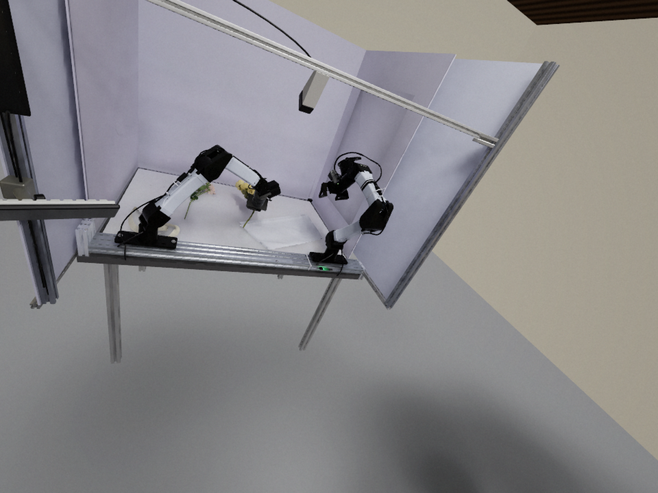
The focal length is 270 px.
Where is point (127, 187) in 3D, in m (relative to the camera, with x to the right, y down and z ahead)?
(-1.041, -0.298, 1.286)

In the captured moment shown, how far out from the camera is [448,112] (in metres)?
1.098

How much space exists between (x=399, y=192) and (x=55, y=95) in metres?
1.239

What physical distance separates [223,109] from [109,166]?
0.706 m

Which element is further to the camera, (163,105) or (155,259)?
(163,105)

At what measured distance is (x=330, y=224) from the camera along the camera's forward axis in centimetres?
170.7

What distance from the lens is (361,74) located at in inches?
62.62

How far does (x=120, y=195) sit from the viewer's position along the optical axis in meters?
1.189

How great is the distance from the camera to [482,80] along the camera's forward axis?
0.989 m

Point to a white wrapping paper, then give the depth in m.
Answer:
(290,236), 1.443 m

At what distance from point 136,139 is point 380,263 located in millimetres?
1454

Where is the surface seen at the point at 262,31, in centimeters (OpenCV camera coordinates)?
(-34.8, -109.5, 133.9)

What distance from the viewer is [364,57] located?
1577 mm

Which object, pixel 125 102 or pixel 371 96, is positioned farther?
pixel 371 96

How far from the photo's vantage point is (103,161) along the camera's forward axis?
3.084 ft

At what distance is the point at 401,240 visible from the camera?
123.7 cm

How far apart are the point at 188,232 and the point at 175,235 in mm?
65

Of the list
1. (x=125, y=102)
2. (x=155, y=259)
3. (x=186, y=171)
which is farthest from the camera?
(x=186, y=171)
